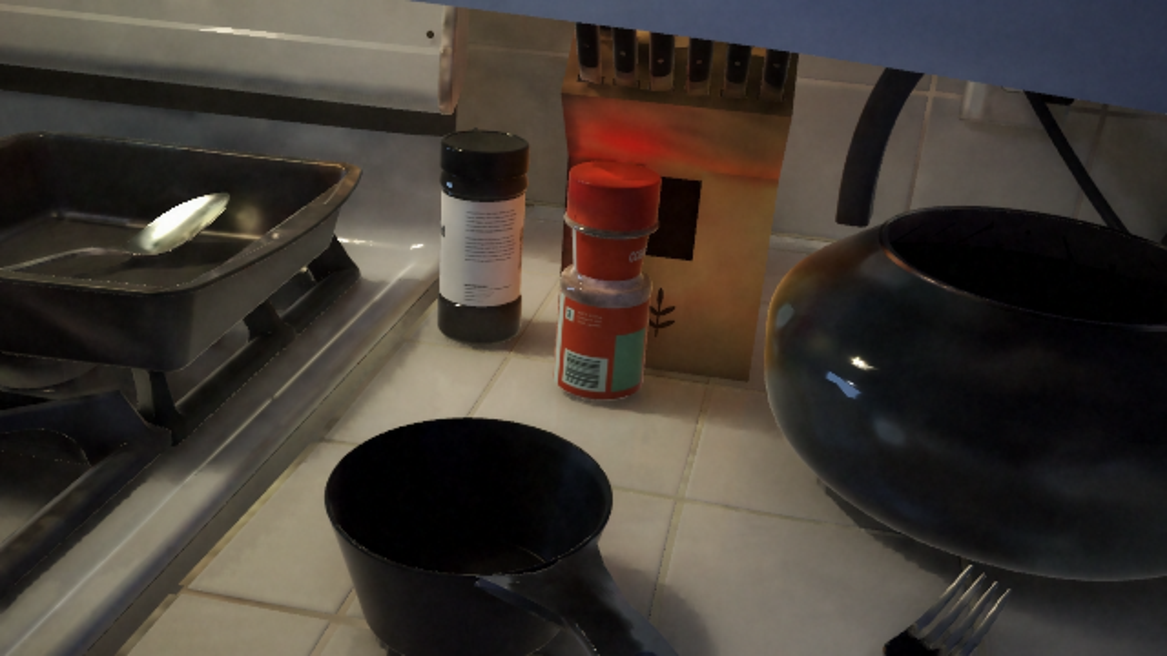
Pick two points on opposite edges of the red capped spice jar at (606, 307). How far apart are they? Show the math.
Actual size ≈ 4.4 cm
Edges: (558, 304), (649, 311)
Size in pixels = √((649 − 558)² + (311 − 304)²) = 91 px
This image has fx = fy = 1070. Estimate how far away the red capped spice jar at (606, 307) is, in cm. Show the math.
Depth = focal length × actual size / size in pixels = 1070 × 4.4 / 91 = 51.7 cm
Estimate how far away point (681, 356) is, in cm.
55.5
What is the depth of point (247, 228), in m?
0.633
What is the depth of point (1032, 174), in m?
0.727
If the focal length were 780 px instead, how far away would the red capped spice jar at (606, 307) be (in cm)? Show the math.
Depth = focal length × actual size / size in pixels = 780 × 4.4 / 91 = 37.7 cm
